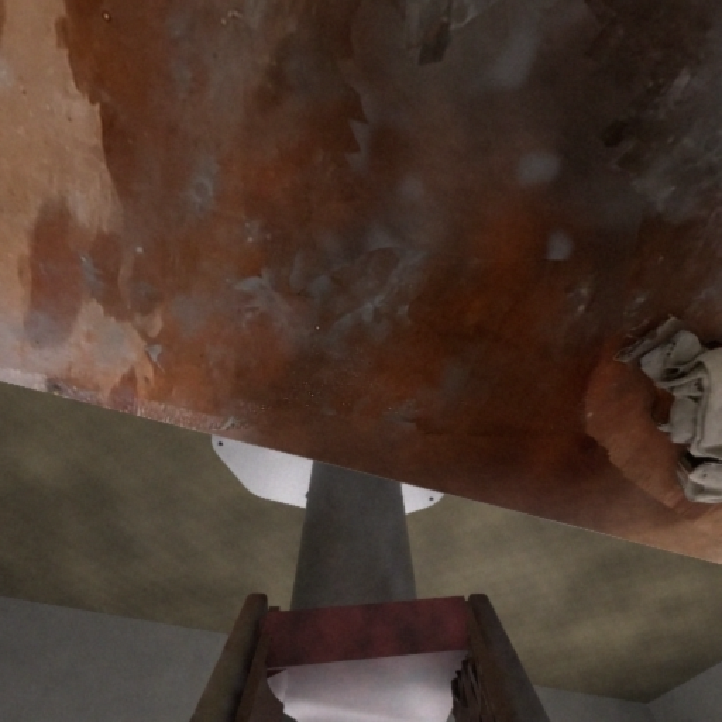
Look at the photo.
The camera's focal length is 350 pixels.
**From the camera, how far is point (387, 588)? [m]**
I'd estimate 0.382 m.

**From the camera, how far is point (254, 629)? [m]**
I'd estimate 0.061 m.

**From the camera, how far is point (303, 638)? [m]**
I'd estimate 0.061 m.

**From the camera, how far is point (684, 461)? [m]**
I'd estimate 0.323 m.

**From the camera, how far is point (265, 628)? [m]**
I'd estimate 0.062 m.

